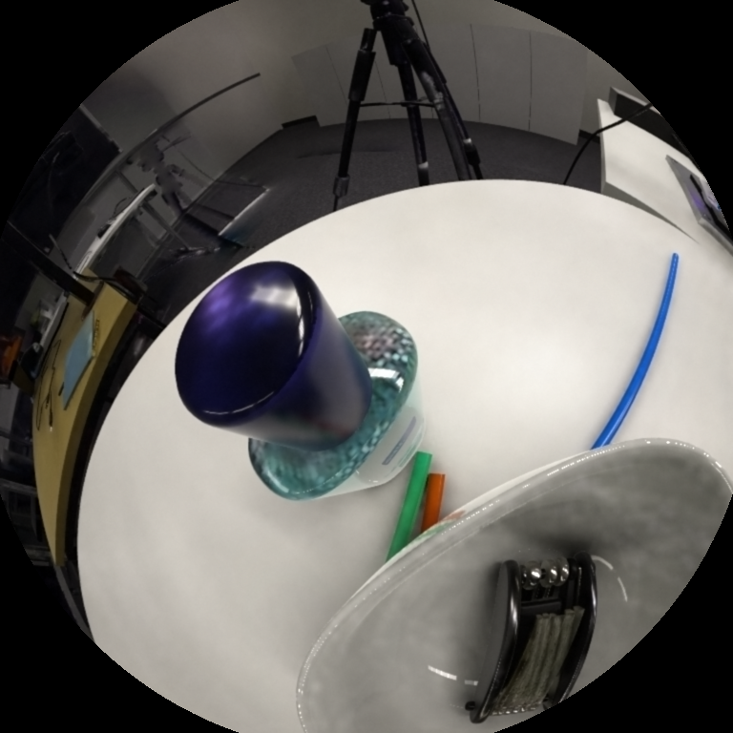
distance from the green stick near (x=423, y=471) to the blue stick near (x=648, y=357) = 0.158 meters
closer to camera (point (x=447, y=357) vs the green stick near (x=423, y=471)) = the green stick near (x=423, y=471)
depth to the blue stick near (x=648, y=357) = 0.099 meters
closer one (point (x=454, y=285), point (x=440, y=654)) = point (x=440, y=654)
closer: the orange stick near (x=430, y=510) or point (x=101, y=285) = the orange stick near (x=430, y=510)
